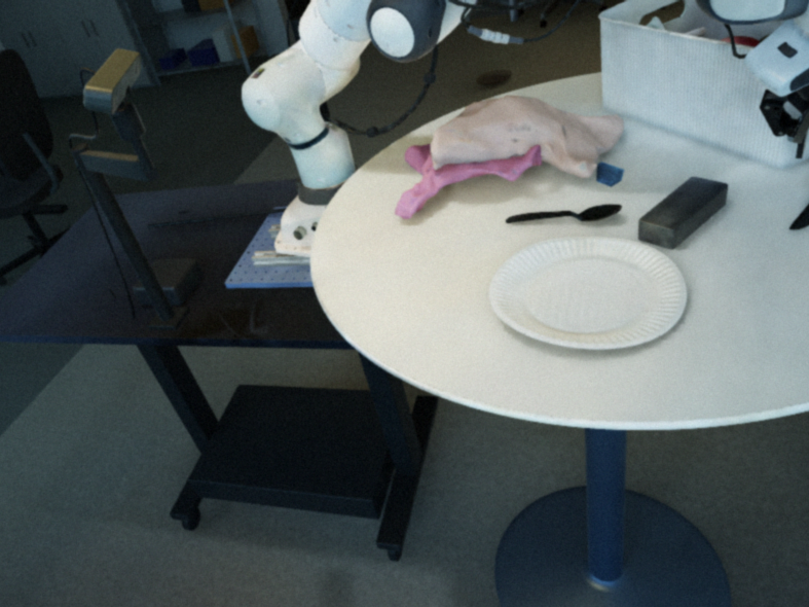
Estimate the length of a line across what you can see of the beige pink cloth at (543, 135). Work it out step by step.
Actual size ≈ 28.9 cm
Edges: (437, 130), (617, 140)
Size in the image = √((617 - 437)² + (140 - 130)²) = 180 px
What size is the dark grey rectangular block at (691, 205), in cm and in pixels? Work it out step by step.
Actual size ≈ 13.2 cm
Edges: (646, 242), (720, 182)
Size in the image = √((720 - 646)² + (242 - 182)²) = 95 px
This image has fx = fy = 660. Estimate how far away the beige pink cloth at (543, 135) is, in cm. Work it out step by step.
Distance = focal length × actual size / size in the image = 660 × 28.9 / 180 = 106.0 cm
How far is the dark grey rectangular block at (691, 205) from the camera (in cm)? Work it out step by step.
Distance = focal length × actual size / size in the image = 660 × 13.2 / 95 = 91.7 cm
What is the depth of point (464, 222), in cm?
101.9
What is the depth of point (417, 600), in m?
1.733
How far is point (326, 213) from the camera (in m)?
1.153
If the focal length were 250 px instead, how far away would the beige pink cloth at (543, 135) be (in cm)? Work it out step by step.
Distance = focal length × actual size / size in the image = 250 × 28.9 / 180 = 40.1 cm
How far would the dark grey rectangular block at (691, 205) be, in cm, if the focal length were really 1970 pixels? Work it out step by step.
Distance = focal length × actual size / size in the image = 1970 × 13.2 / 95 = 273.7 cm
